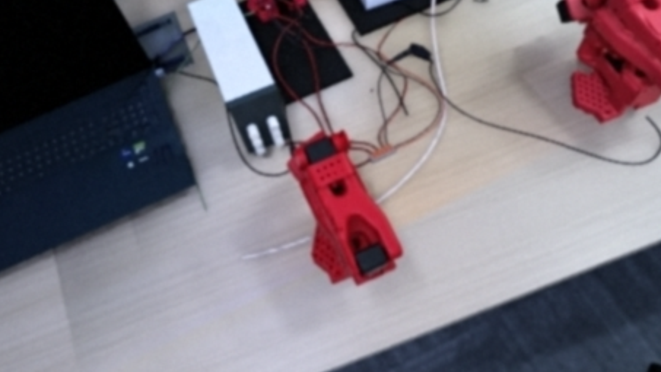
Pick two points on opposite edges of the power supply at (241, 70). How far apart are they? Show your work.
Actual size: about 7.0 cm
Endpoints: (217, 81), (263, 62)
Apparent size = sqrt((263 - 217)^2 + (81 - 62)^2) = 50 px
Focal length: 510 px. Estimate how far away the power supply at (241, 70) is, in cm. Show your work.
Depth = focal length * actual size / apparent size = 510 * 7.0 / 50 = 71.4 cm
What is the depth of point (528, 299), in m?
1.322
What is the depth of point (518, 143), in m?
0.726
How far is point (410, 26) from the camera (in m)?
0.861
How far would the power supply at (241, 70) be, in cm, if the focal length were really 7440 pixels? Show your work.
Depth = focal length * actual size / apparent size = 7440 * 7.0 / 50 = 1041.6 cm
